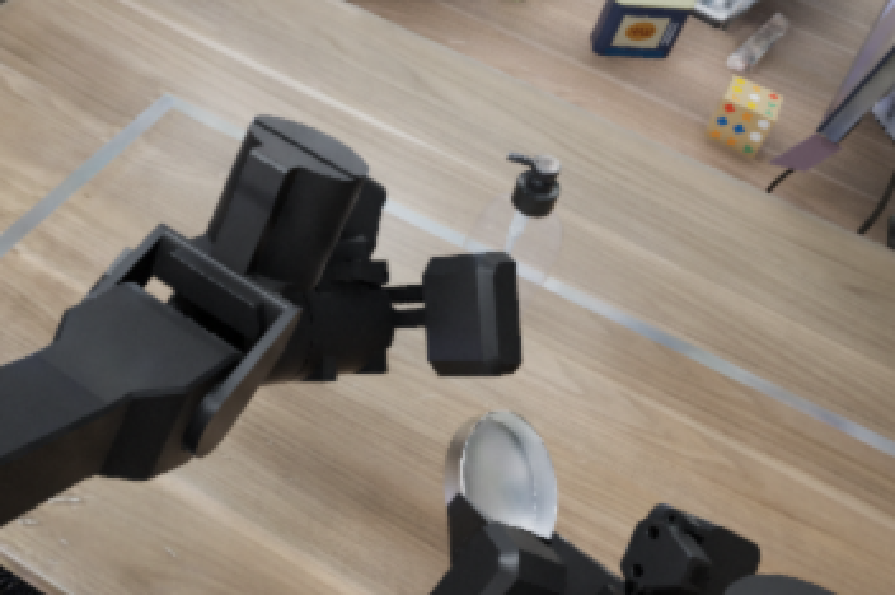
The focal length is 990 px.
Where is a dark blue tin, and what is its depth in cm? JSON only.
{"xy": [631, 29], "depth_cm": 118.5}
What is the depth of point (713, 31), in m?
1.291
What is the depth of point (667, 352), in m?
0.865
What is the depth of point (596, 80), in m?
1.178
